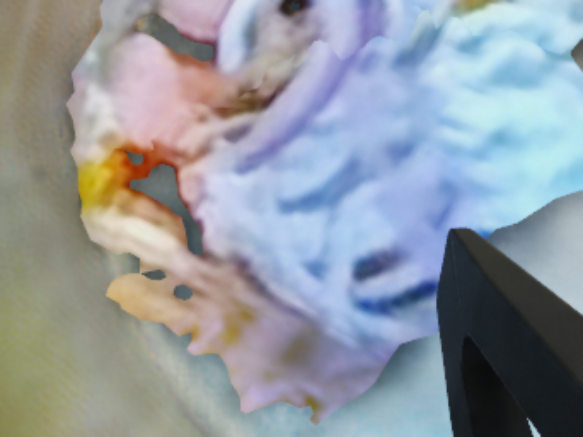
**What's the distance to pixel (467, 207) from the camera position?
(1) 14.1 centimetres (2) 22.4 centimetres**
2

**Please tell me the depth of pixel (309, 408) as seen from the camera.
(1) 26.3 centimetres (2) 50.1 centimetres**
1

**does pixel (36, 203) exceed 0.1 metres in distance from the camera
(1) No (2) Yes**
2

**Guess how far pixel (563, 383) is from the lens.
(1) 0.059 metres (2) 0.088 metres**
2

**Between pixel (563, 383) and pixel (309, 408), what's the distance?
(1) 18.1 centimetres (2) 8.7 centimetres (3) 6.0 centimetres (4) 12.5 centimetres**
1

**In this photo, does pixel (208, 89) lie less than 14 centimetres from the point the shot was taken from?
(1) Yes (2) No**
2

